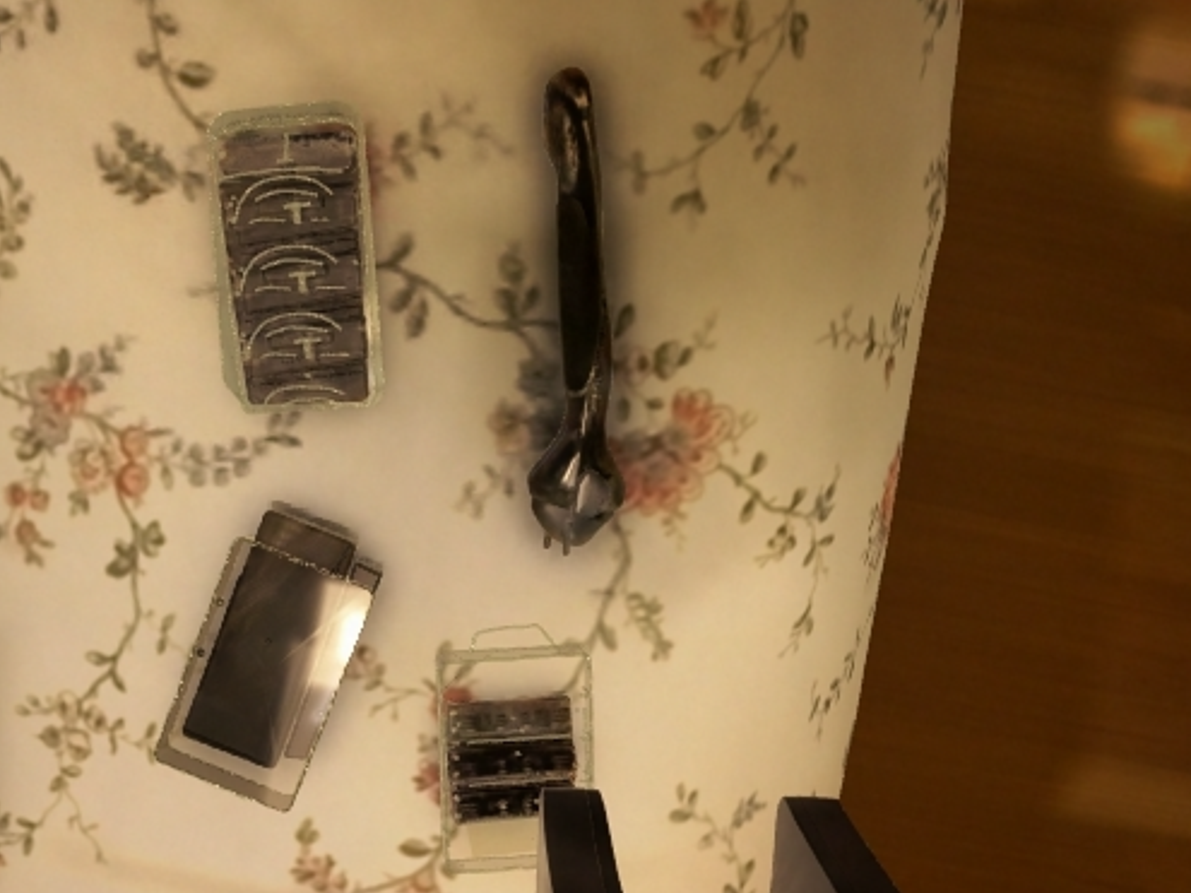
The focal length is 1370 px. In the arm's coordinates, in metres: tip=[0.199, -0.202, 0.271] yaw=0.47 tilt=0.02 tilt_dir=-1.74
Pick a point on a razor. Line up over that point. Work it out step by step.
Razor: pixel (590, 482)
Going straight down, the gripper lands at: (565, 502)
Gap right in the image ≈ 0.007 m
Gap up in the image ≈ 0.007 m
Image right, in the arm's axes = (cos(yaw), sin(yaw)) = (cos(0.47), sin(0.47)) = (0.892, 0.453)
Image up, in the arm's axes = (-sin(yaw), cos(yaw)) = (-0.453, 0.892)
Move = gap right × image right + gap up × image up = 0.007 × (0.892, 0.453) + 0.007 × (-0.453, 0.892) = (0.003, 0.009) m
New position = tip + move = (0.199, -0.202) + (0.003, 0.009) = (0.202, -0.193) m
Length of the move = √(0.003² + 0.009²) = 0.009 m
Lined up to begin with (within 0.02 m)? 0.009 < 0.02, so yes
